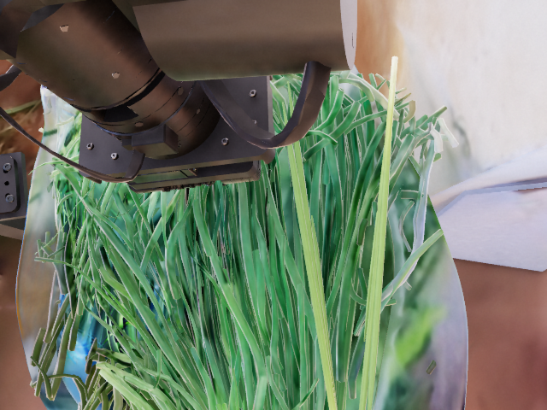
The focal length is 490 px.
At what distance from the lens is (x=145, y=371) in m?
0.423

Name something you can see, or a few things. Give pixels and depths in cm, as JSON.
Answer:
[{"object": "yellow-green stalk", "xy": [324, 336], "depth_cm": 38.6}]

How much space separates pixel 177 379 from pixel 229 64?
348mm

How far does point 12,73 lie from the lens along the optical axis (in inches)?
10.10

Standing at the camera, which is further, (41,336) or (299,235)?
(41,336)

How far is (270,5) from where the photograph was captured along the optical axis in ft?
0.421

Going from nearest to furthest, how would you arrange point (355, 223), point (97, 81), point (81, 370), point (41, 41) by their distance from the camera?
point (41, 41)
point (97, 81)
point (355, 223)
point (81, 370)

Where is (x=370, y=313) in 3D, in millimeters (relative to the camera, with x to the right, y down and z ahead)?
(78, 87, 393)

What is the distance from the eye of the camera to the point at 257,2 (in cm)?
12.8

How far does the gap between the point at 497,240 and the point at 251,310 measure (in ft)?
1.889

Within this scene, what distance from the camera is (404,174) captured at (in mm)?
472

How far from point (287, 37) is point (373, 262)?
29.4 centimetres

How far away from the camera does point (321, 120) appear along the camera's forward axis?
1.425ft

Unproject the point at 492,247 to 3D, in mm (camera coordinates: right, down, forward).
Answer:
(396, 76, 879)

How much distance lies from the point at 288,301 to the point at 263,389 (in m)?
0.073

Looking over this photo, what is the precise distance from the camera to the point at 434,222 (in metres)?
0.470

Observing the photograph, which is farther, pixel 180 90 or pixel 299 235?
pixel 299 235

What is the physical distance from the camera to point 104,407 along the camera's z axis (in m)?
0.468
